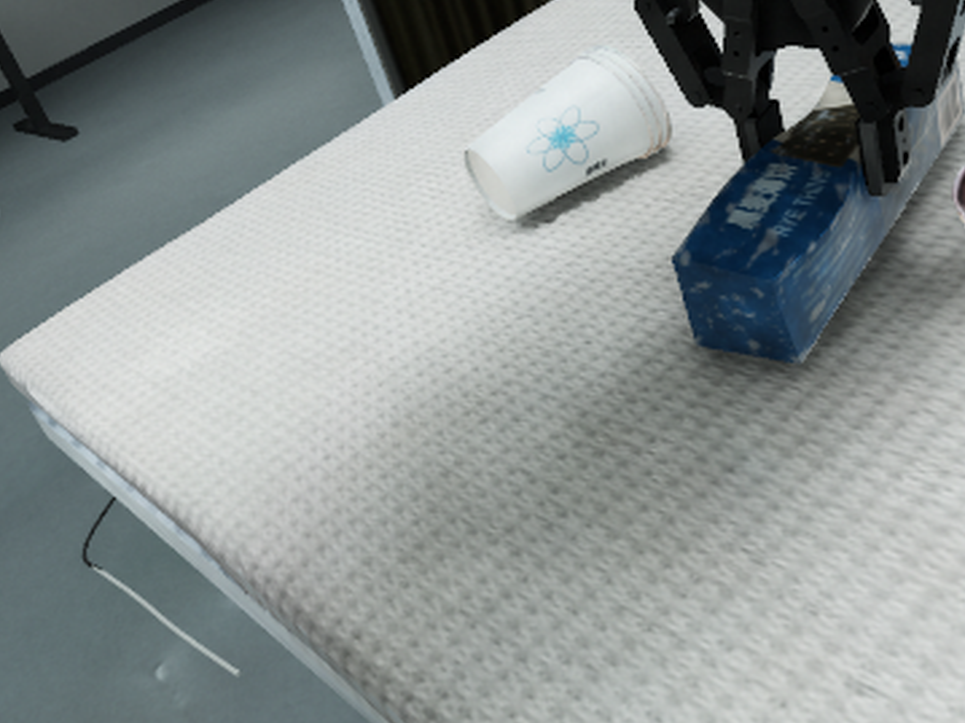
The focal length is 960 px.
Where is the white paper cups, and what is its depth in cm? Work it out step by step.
Pixel: (501, 165)
Edges: (481, 195), (652, 80)
Size in the image = sqrt((652 - 481)^2 + (195 - 80)^2) = 206 px
True size ≈ 11.8 cm
Depth = focal length * true size / size in the image = 960 * 11.8 / 206 = 55.0 cm
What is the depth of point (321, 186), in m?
0.708
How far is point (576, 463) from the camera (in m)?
0.375
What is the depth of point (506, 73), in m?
0.780
